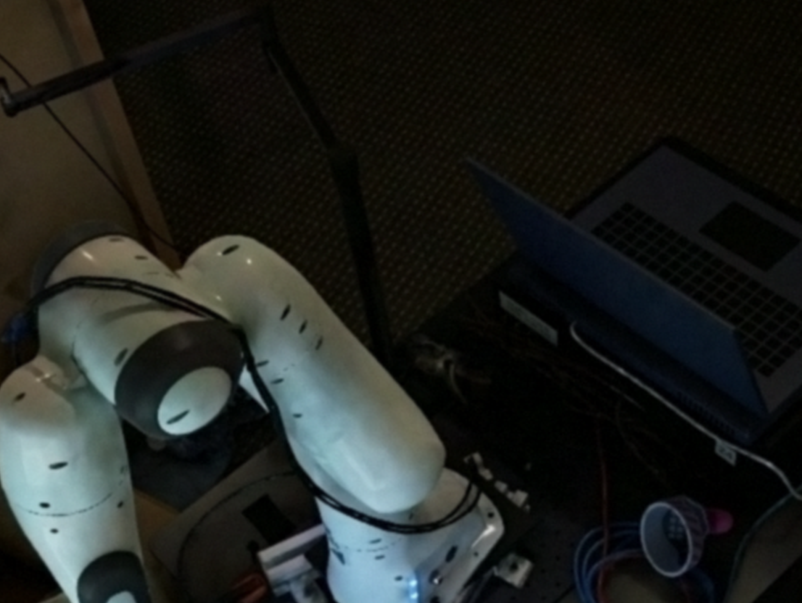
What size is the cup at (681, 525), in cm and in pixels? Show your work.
Real size: about 9.3 cm
Edge pixels: (649, 560), (702, 504)
Size in the image = sqrt((702 - 649)^2 + (560 - 504)^2) = 77 px
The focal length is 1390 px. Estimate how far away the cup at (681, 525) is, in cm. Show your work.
Depth = focal length * real size / size in the image = 1390 * 9.3 / 77 = 167.9 cm
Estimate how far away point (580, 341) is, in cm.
176.5
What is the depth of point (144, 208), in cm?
271.9
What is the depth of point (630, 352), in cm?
172.8
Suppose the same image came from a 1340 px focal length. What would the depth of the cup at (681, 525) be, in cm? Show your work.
Depth = focal length * real size / size in the image = 1340 * 9.3 / 77 = 161.8 cm
